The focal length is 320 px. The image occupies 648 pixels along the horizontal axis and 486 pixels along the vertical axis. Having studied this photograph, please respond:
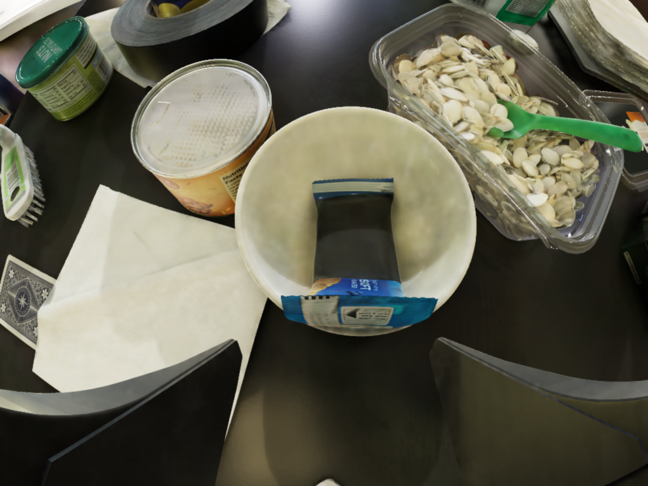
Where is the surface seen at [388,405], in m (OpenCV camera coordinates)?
(0.040, 0.101, 0.179)

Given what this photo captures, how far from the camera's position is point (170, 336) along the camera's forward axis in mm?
182

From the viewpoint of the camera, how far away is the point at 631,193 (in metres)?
0.23

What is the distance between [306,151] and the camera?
0.17 meters

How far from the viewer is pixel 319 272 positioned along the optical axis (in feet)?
0.50

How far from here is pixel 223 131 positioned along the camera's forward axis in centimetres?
15.9

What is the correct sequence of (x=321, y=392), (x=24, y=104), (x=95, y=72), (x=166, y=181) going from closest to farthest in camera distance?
(x=166, y=181), (x=321, y=392), (x=95, y=72), (x=24, y=104)

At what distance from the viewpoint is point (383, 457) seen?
0.17m

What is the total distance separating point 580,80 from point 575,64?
31 mm

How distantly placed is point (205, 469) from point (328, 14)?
14.22 inches

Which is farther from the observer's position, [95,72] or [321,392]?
[95,72]

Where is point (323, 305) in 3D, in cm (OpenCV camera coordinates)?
(0.0, 2.0, 10.1)

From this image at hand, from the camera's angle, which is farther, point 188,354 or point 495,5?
point 495,5

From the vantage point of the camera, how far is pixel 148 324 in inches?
7.20

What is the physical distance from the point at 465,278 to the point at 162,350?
0.20 metres

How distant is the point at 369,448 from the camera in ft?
0.56

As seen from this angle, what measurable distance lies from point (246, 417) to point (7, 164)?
0.31 m
